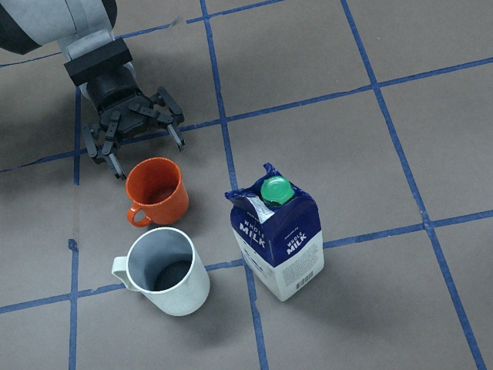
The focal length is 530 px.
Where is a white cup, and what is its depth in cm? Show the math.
Pixel: (171, 252)
Endpoints: (135, 240), (201, 305)
Size in the image = √((201 − 135)² + (305 − 240)²) = 93 px
Real size ≈ 11.9 cm
Distance = focal length × real size ÷ size in the image = 530 × 11.9 ÷ 93 = 67.8 cm
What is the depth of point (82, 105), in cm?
89.2
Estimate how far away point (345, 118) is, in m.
0.792
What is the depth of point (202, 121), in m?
0.834
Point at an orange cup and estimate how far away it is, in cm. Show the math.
Pixel: (170, 197)
Endpoints: (155, 157), (158, 224)
Size in the image = √((158 − 155)² + (224 − 157)²) = 67 px
Real size ≈ 9.4 cm
Distance = focal length × real size ÷ size in the image = 530 × 9.4 ÷ 67 = 74.4 cm
